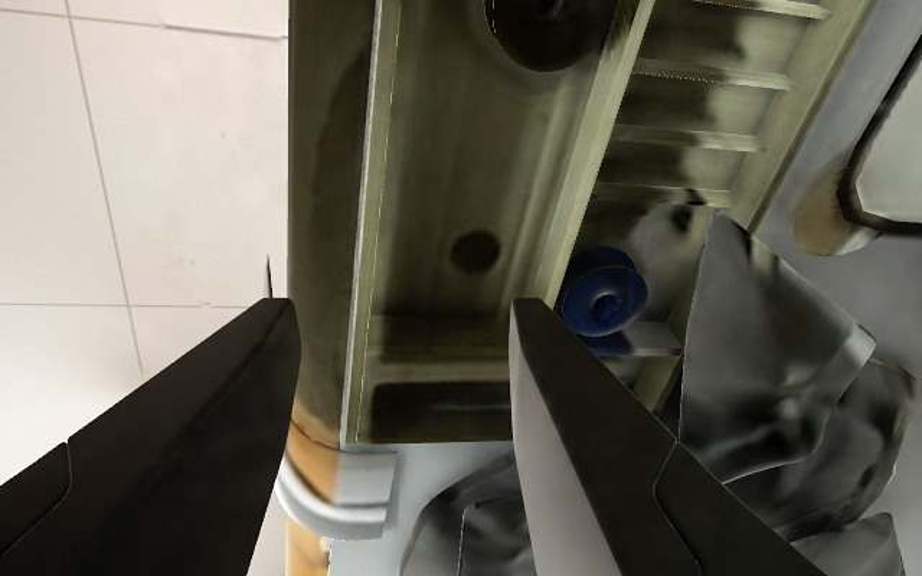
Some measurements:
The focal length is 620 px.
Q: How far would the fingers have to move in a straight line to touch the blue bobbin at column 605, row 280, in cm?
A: The Euclidean distance from the gripper fingertips to the blue bobbin at column 605, row 280 is 6.7 cm.
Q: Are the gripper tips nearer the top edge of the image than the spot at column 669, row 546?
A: Yes.
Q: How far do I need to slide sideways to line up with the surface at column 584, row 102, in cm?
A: Lining my fingers up with the surface at column 584, row 102 takes a sideways move of 3.3 cm to the right.
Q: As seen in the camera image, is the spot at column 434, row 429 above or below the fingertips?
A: The spot at column 434, row 429 appears below the fingertips in the camera image.
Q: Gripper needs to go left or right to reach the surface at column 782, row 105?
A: In the photo, the surface at column 782, row 105 is found to the right of the gripper.
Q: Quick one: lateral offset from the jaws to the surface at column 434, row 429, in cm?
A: To be in line with the surface at column 434, row 429, the fingertips should slide 0.1 cm to the right.
